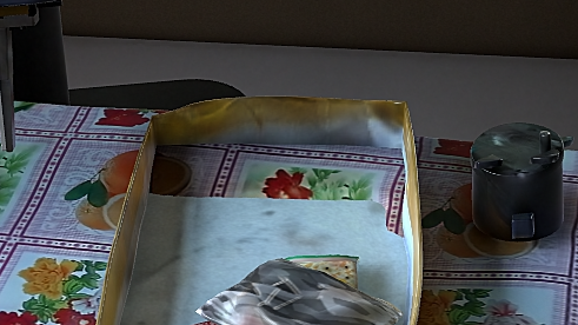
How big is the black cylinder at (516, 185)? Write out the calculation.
Real span: about 8.2 cm
Endpoints: (509, 241), (525, 122)
Apparent span = sqrt((525 - 509)^2 + (241 - 122)^2) = 120 px
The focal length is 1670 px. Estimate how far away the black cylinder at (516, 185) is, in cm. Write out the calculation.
Depth = focal length * real span / apparent span = 1670 * 8.2 / 120 = 114.1 cm
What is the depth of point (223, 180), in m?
1.18
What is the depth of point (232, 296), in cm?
101.4
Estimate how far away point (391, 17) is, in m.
2.89
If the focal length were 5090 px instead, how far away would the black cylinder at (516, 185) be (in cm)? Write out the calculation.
Depth = focal length * real span / apparent span = 5090 * 8.2 / 120 = 347.8 cm
